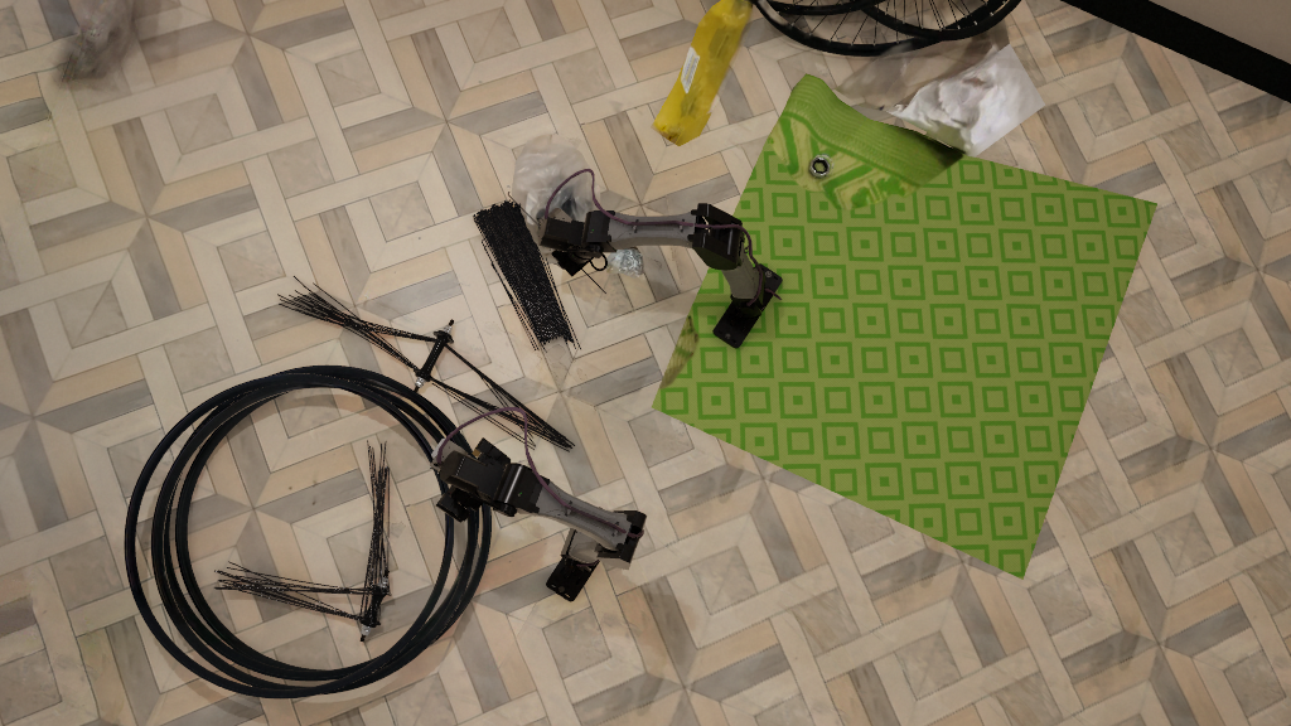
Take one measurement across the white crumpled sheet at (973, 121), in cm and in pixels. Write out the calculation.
True size ≈ 18.9 cm
Edge pixels: (949, 79), (988, 146)
Size in the image = √((988 − 949)² + (146 − 79)²) = 78 px
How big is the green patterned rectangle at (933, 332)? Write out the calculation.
True size ≈ 76.0 cm
Edge pixels: (780, 276), (1090, 391)
Size in the image = √((1090 − 780)² + (391 − 276)²) = 331 px
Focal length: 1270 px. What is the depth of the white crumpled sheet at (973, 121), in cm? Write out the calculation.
Distance = focal length × true size ÷ size in the image = 1270 × 18.9 ÷ 78 = 307.7 cm
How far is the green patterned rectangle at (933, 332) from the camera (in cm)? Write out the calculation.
Distance = focal length × true size ÷ size in the image = 1270 × 76.0 ÷ 331 = 291.6 cm
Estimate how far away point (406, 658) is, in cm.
246.6
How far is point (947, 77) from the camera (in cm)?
305.8
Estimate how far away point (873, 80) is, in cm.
302.1
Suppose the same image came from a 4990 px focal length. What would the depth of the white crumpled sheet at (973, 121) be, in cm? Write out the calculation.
Distance = focal length × true size ÷ size in the image = 4990 × 18.9 ÷ 78 = 1209.1 cm
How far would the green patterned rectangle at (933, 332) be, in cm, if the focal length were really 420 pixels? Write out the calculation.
Distance = focal length × true size ÷ size in the image = 420 × 76.0 ÷ 331 = 96.4 cm
